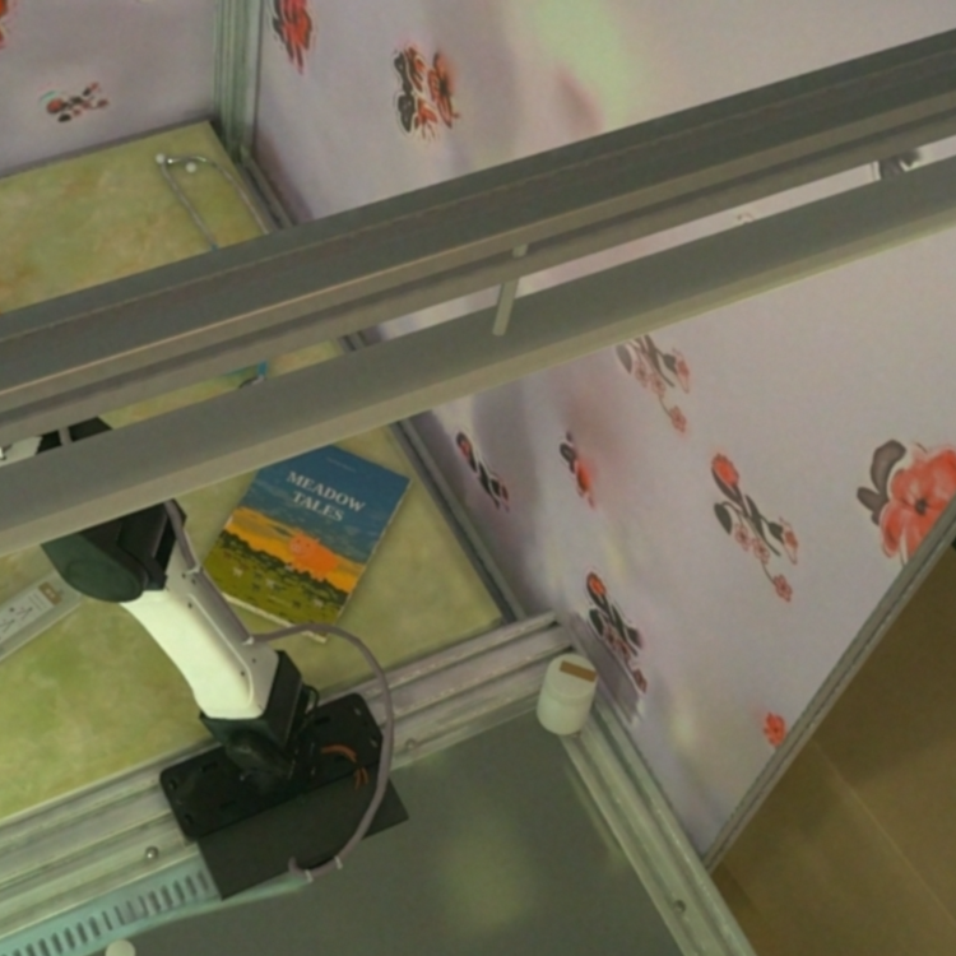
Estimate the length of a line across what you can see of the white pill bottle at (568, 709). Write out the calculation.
Actual size ≈ 4.7 cm
Opposite edges: (538, 702), (587, 714)
Size in pixels = √((587 - 538)² + (714 - 702)²) = 50 px
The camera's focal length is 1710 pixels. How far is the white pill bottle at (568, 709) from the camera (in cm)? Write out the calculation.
Distance = focal length × actual size / size in pixels = 1710 × 4.7 / 50 = 160.7 cm
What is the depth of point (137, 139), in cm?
195.4
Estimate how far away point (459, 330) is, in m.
0.647
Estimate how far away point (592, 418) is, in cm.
147.0
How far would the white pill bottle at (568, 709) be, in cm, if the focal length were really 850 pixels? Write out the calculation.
Distance = focal length × actual size / size in pixels = 850 × 4.7 / 50 = 79.9 cm
